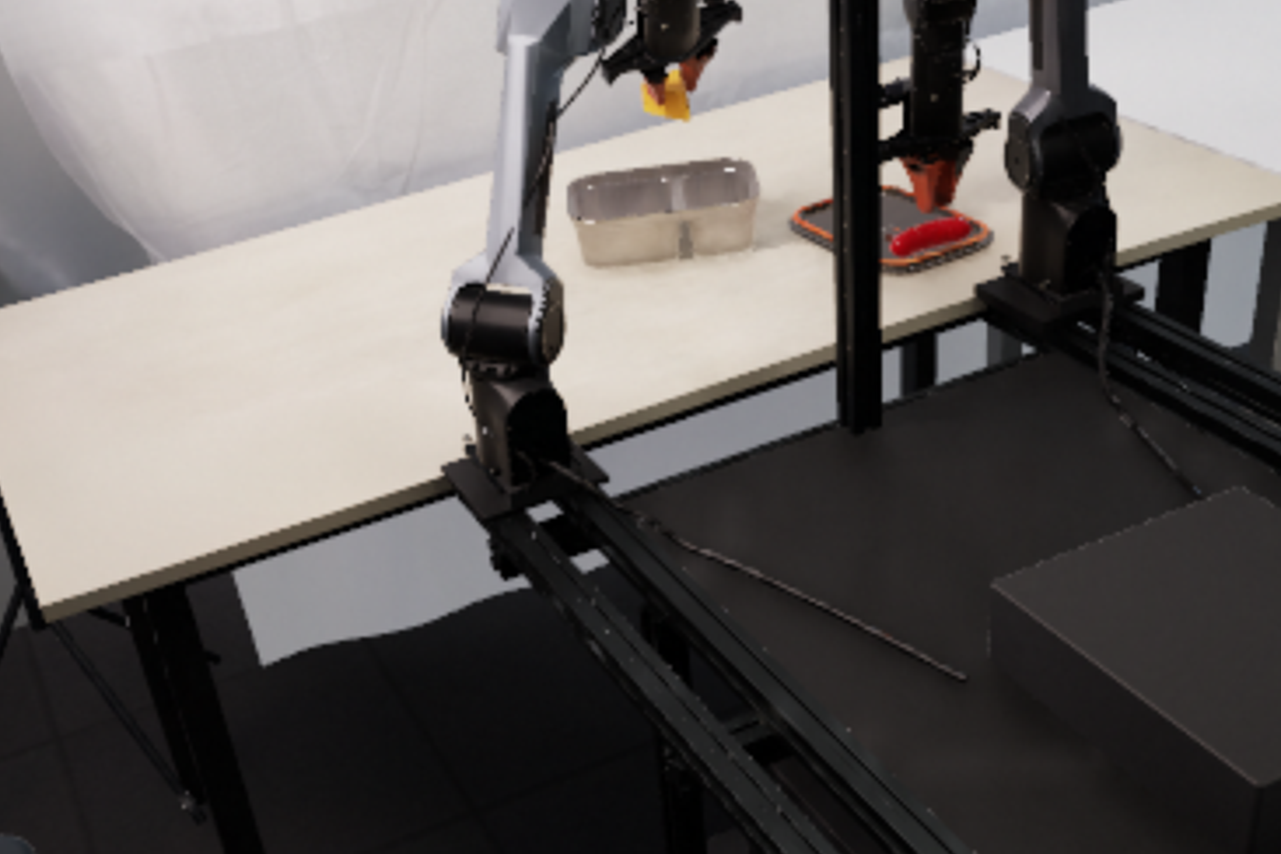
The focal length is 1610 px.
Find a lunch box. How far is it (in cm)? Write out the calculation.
Position in the image: (726, 194)
Edges: (572, 223), (759, 201)
Size in pixels = sqrt((759 - 572)**2 + (223 - 201)**2) = 188 px
True size ~ 20.8 cm
Depth = focal length * true size / size in pixels = 1610 * 20.8 / 188 = 178.1 cm
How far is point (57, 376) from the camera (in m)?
1.797
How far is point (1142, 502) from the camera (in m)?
1.348
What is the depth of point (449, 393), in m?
1.637
